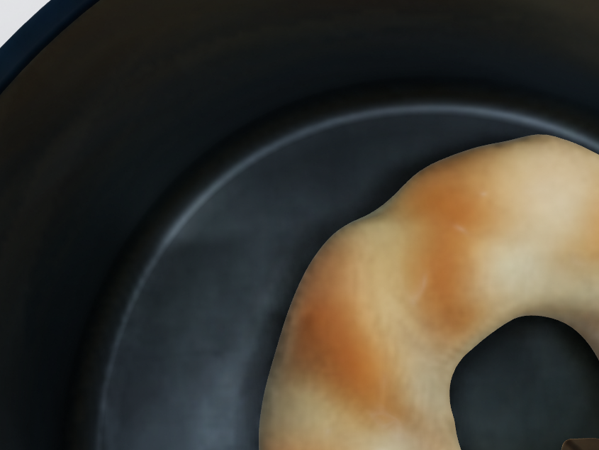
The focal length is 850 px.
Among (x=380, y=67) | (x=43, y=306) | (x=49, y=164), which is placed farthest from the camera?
(x=380, y=67)

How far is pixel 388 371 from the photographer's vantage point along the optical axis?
15.0 centimetres

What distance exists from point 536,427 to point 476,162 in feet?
0.19

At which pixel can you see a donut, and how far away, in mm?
(468, 277), 155 mm

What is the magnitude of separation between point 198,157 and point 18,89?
7.5cm

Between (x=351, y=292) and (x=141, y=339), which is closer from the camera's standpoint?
(x=351, y=292)

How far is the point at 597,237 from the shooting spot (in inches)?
6.09

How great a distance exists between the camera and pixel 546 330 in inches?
6.95

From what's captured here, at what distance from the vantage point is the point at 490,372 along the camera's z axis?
6.91 inches

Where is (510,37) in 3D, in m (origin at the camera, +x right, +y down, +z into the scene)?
(0.038, -0.034, 0.155)

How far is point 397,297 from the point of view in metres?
0.15

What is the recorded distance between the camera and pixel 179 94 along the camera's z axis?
0.14 metres

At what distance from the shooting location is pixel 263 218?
17.9 centimetres

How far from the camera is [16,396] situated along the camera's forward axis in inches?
5.69

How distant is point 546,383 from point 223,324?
0.07 m

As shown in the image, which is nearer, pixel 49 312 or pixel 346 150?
pixel 49 312

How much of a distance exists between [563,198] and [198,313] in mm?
76

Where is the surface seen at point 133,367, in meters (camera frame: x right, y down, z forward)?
(-0.034, 0.029, 0.176)
